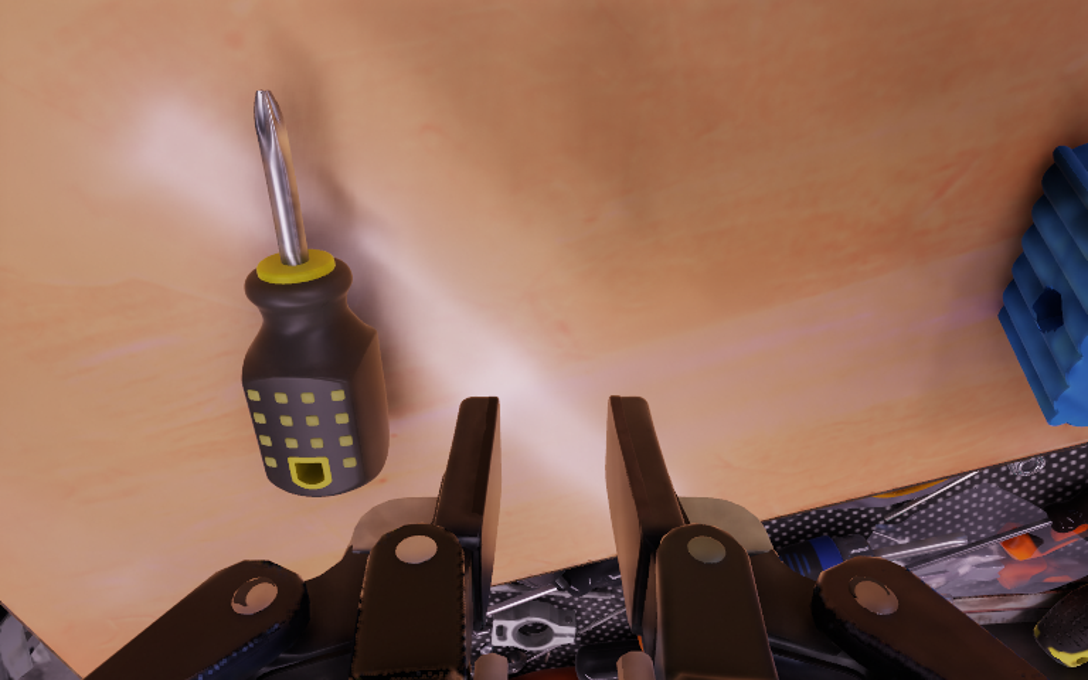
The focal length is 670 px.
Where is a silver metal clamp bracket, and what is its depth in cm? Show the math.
Position in the image: (564, 624)
Edge pixels: (493, 625), (576, 625)
Span in pixels = 576 − 493 = 83 px
Real span ≈ 5.0 cm
Distance = focal length × real span ÷ span in pixels = 670 × 5.0 ÷ 83 = 40.4 cm
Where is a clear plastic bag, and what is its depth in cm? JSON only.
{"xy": [1051, 563], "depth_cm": 36.7}
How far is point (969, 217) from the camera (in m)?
0.164
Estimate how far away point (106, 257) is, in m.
0.170
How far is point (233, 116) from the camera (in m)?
0.154
